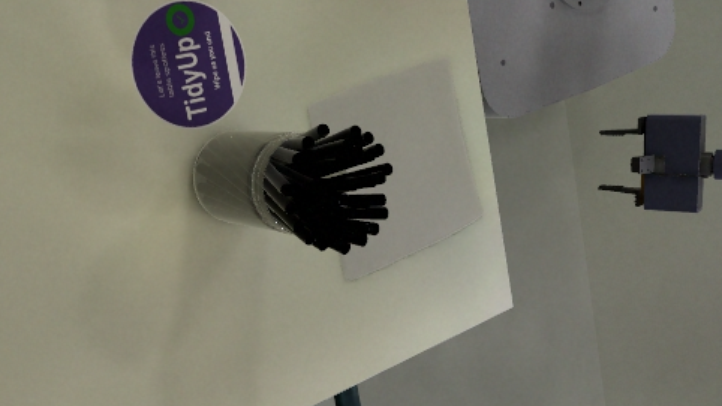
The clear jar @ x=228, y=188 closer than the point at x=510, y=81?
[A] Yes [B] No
[A]
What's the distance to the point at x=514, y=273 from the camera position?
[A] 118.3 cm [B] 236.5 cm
[B]
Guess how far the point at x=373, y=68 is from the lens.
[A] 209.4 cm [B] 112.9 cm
[B]
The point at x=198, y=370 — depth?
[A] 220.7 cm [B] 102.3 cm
[B]
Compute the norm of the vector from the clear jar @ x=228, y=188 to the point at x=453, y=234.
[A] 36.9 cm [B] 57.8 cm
[A]
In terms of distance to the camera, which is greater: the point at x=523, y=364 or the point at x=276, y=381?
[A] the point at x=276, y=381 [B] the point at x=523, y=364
[B]
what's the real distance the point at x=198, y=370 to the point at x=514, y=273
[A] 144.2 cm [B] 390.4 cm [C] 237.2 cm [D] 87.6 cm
[A]
